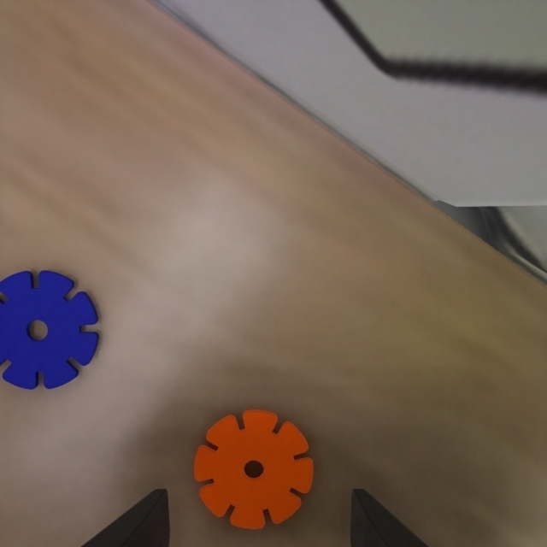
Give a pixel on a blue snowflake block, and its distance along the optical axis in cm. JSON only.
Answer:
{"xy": [15, 325], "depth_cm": 13.6}

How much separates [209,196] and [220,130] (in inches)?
0.72

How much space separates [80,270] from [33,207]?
0.071 feet

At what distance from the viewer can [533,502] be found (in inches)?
5.58

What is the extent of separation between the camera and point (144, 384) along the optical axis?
13.9 centimetres

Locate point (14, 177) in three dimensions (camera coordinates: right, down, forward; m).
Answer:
(-0.072, -0.026, 0.137)

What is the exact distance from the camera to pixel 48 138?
13.7 centimetres

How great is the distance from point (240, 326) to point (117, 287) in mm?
36

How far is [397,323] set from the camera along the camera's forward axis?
13.9 cm

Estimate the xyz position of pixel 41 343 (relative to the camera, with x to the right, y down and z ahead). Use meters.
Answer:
(-0.064, 0.019, 0.136)

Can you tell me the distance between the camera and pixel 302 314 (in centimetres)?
13.9

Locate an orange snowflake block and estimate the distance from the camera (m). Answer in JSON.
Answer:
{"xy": [277, 486], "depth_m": 0.138}

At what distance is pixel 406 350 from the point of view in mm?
140

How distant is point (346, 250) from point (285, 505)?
73mm

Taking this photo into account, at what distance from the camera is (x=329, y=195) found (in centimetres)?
13.8

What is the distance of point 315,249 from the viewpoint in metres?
0.14
